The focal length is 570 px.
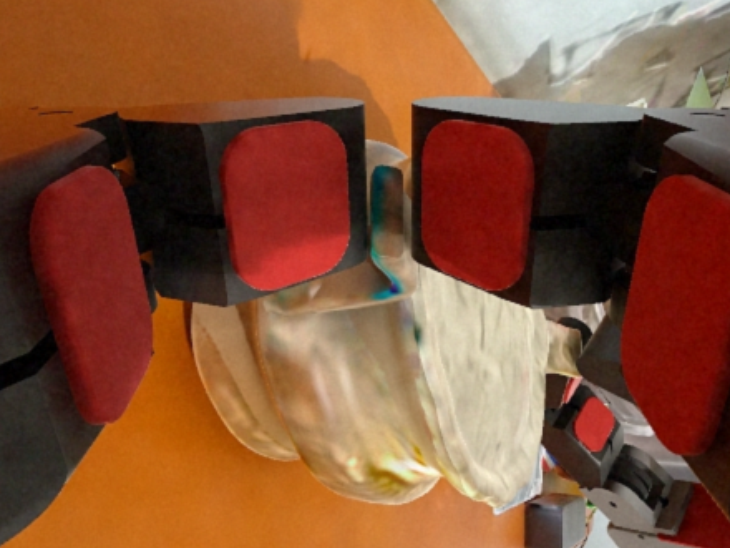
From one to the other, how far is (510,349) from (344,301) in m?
0.088

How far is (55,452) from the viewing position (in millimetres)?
72

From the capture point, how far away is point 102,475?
0.713 ft

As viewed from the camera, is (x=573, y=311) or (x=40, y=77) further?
(x=573, y=311)

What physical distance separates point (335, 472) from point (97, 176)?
0.158 m

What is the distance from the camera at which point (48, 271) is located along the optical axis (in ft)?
0.226

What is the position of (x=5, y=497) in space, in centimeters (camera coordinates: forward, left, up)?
(6.8, 4.2, -2.6)

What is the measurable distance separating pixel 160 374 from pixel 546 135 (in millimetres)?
195

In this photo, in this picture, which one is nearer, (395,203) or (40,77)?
(395,203)

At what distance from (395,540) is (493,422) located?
0.729 ft

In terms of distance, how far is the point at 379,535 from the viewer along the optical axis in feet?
1.232

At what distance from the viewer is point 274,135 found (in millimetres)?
116

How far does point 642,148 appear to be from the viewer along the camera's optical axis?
10.2 centimetres

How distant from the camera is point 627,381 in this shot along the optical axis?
0.086 meters

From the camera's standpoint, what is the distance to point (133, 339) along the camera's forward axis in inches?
3.60

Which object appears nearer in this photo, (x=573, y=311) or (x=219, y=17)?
(x=219, y=17)

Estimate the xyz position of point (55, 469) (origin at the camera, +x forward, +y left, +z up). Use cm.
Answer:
(7.2, 3.9, -2.5)

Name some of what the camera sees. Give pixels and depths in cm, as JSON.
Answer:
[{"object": "small black box", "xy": [548, 523], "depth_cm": 62.2}]
